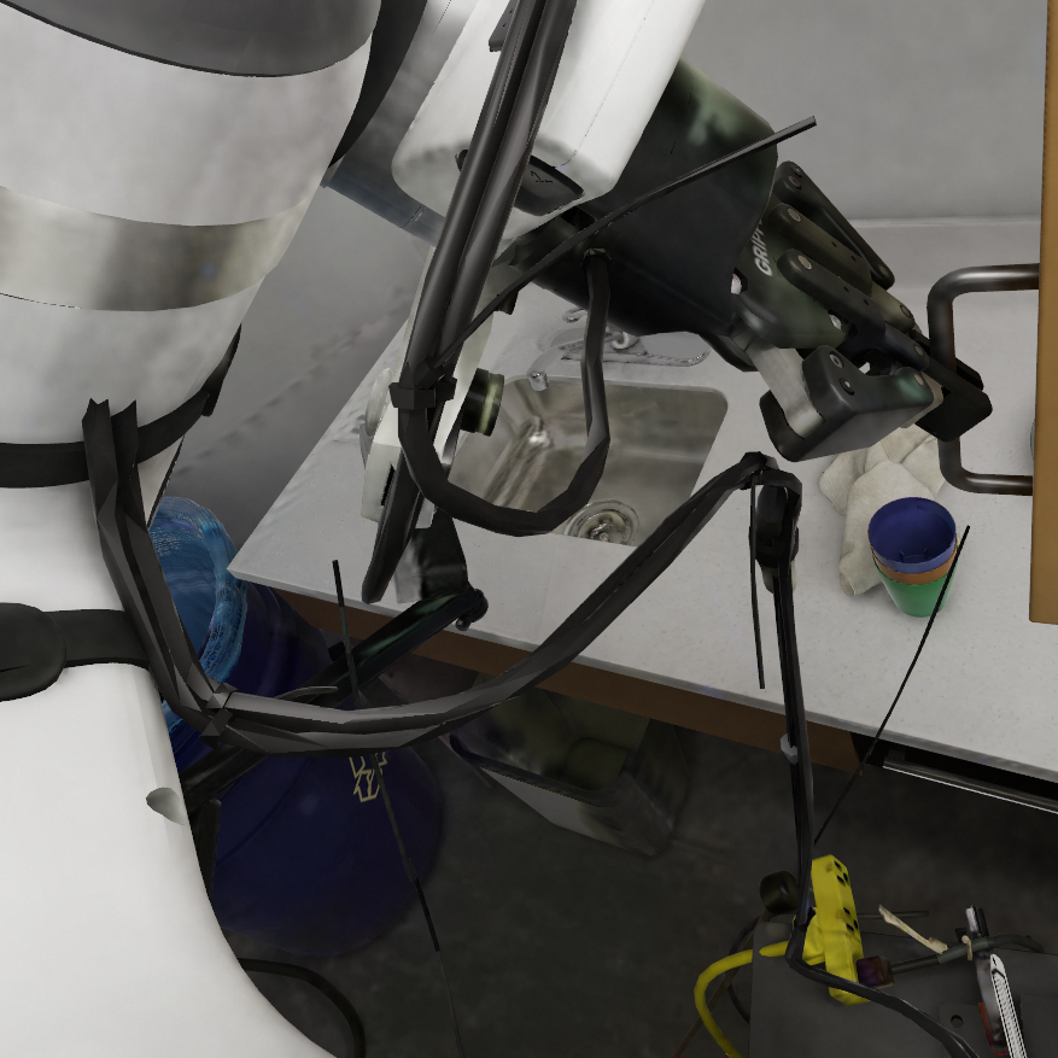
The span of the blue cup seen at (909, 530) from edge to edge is 77 mm.
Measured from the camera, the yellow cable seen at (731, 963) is 808 mm away.
